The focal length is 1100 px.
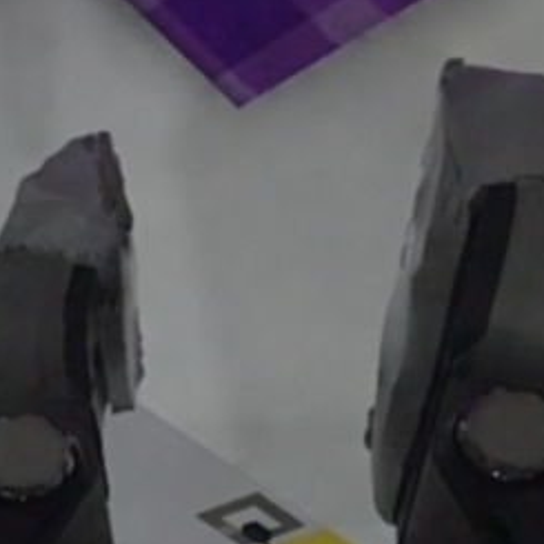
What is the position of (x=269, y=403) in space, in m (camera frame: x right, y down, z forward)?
(-0.001, 0.052, 0.435)

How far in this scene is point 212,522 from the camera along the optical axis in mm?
1724

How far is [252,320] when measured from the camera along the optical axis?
394 millimetres

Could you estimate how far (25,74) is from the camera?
312mm

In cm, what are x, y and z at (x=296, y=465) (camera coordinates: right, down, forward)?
(1.0, 8.3, 47.1)

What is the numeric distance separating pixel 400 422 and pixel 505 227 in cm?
3.4

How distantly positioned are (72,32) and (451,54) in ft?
0.334

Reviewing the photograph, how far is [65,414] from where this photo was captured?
0.309ft

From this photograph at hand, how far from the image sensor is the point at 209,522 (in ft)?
5.658

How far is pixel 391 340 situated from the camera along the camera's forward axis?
12.2 cm

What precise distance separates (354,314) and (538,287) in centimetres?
30.1

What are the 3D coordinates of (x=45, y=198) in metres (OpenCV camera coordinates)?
(-0.023, -0.008, 0.112)

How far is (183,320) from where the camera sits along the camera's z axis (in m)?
0.397

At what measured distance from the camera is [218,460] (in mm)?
1596

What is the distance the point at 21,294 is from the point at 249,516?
164.3cm

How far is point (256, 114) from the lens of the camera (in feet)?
1.050

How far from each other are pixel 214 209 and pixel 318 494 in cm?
18.6
